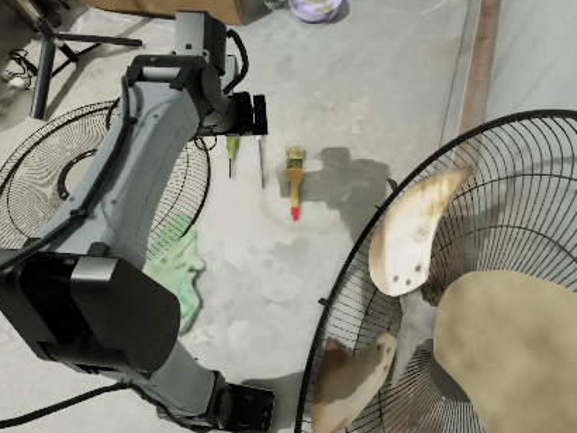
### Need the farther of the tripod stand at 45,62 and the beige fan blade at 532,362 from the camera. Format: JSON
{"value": "tripod stand"}

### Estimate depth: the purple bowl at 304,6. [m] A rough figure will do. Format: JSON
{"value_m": 1.01}

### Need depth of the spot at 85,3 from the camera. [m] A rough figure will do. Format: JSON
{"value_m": 1.12}

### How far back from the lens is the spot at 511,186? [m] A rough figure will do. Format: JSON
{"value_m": 0.49}

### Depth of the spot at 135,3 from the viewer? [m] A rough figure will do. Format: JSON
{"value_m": 1.05}

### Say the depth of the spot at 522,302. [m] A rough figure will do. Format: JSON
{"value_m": 0.27}

